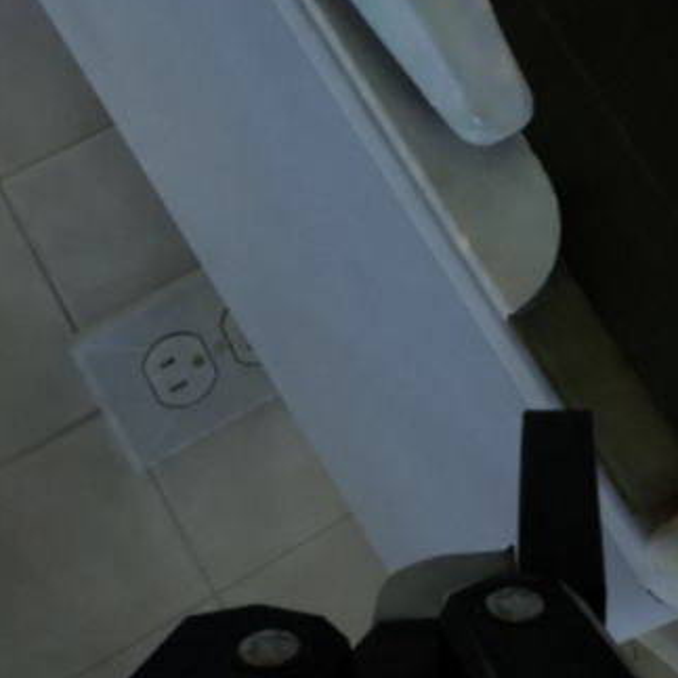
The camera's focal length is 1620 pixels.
camera range to the spot at pixel (160,412): 0.731m
d_depth(the spot at pixel (280,328), the spot at pixel (359,208)): 0.122m
the spot at pixel (359,208) / the spot at pixel (532,294) distance: 0.054m
